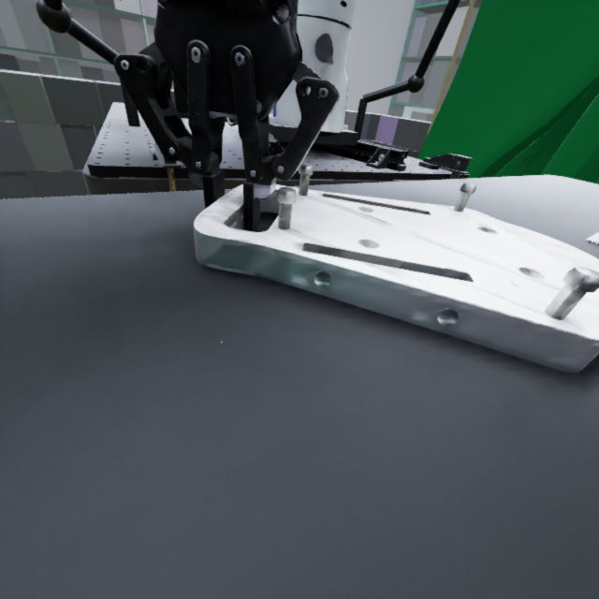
the white board at (484,280) observed depth:
157 mm
depth order the point at (11,265) vs the point at (175,508) - farther:
the point at (11,265)
distance between the white board at (484,280) and the point at (435,479):
112 mm
the point at (528,372) camera range:
135 mm
farther from camera (the point at (206,170) vs the point at (437,549)):
the point at (206,170)
camera-nearest of the point at (129,224) and the point at (435,479):
the point at (435,479)
3D dist the point at (437,549) to the point at (528,372):
98 mm
